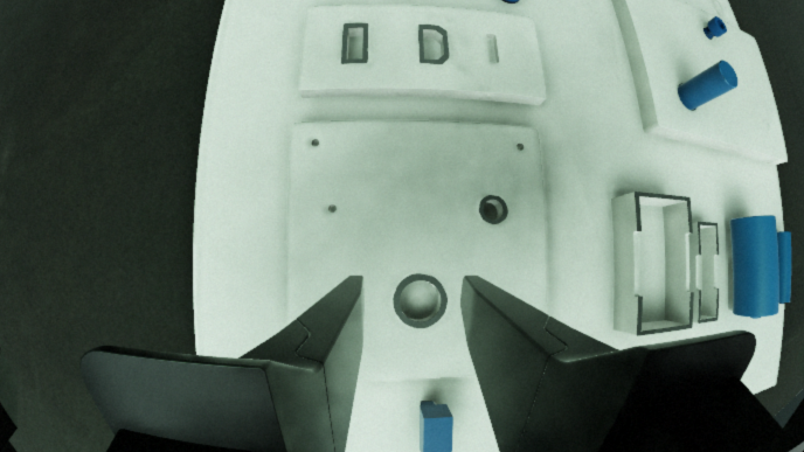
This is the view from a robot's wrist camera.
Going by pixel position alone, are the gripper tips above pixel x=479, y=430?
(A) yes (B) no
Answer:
A
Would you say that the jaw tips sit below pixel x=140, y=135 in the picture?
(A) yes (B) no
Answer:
A
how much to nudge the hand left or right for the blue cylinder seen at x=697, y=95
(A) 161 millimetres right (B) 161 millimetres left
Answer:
A
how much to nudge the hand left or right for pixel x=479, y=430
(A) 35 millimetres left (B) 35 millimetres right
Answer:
B
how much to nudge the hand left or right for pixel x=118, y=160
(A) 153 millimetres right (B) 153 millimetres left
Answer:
B
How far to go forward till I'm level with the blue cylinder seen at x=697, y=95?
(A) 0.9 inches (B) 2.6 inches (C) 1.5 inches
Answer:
B
